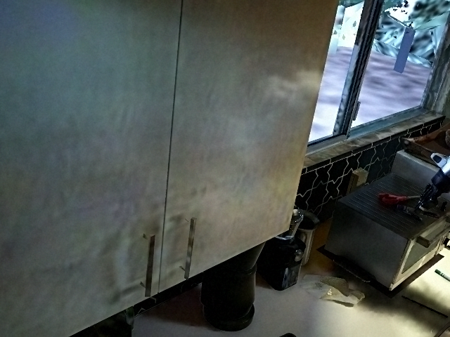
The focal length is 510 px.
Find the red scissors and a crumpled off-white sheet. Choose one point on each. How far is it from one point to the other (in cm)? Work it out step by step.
Red scissors: at (396, 199), depth ≈ 191.8 cm
Crumpled off-white sheet: at (325, 283), depth ≈ 186.6 cm
Difference across the image ≈ 40.8 cm
Depth difference = 191.8 - 186.6 = 5.2 cm
Distance = √(difference across the image² + depth difference²) = √(40.8² + 5.2²) = 41.1 cm
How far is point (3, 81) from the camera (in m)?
0.67
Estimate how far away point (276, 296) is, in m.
1.78
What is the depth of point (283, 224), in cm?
134.0
